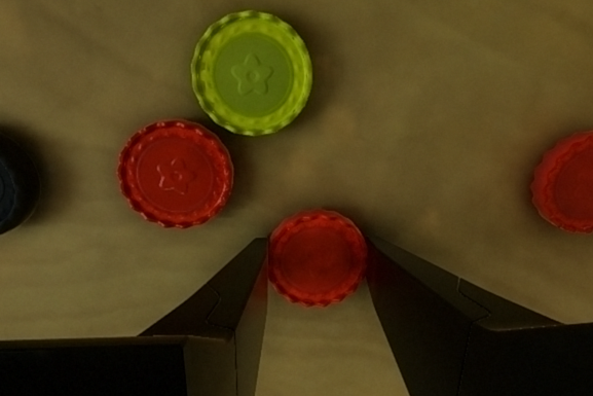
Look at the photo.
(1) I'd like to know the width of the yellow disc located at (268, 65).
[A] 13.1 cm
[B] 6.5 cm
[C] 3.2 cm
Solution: C
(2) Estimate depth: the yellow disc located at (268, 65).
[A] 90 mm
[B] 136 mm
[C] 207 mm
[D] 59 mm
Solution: A
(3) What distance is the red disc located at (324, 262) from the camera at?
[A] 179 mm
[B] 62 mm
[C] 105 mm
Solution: C
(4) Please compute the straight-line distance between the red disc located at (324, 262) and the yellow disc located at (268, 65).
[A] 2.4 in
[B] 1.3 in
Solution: A
